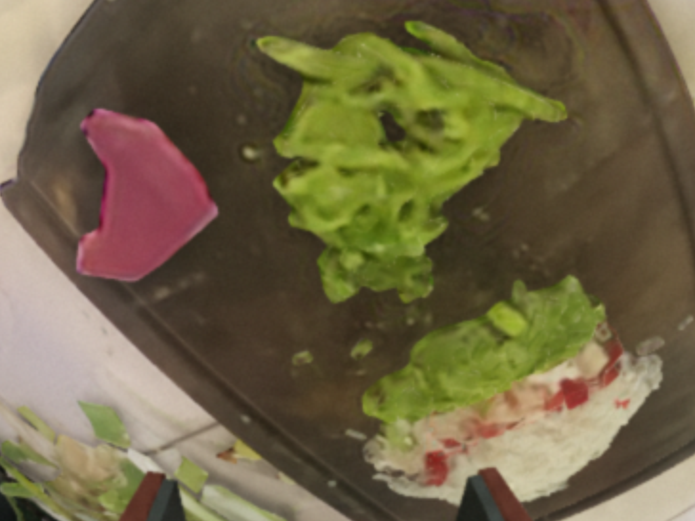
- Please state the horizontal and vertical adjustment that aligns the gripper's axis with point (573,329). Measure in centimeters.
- Right: 7.6cm, up: 3.1cm
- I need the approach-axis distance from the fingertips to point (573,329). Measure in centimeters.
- 2.5cm
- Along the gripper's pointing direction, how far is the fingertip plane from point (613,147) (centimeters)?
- 2.3cm
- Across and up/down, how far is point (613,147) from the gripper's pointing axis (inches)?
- Right: 3.2in, up: 3.3in
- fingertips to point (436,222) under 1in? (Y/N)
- N
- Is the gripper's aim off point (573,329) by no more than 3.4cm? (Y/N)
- N
